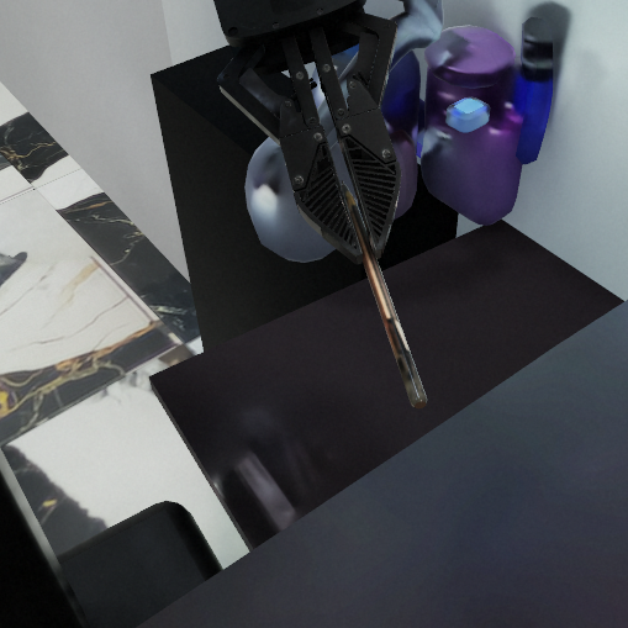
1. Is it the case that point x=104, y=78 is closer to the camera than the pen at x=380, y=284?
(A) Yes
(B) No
B
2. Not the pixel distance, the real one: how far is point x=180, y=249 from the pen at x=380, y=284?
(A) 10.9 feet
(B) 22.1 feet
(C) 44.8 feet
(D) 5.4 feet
D
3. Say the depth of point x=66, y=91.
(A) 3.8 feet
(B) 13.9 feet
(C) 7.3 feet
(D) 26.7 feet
C
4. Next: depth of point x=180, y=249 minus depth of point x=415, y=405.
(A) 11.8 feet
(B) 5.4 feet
B
